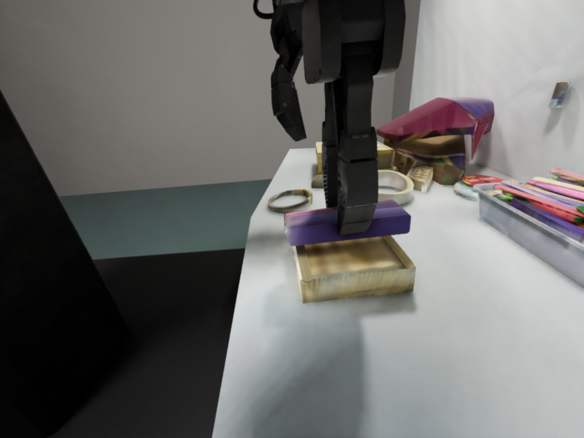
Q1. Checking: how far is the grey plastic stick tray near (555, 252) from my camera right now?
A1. 252mm

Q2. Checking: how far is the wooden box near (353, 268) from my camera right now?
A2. 242mm

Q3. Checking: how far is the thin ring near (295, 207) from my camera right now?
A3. 426mm

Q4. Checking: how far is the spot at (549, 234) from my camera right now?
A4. 255mm

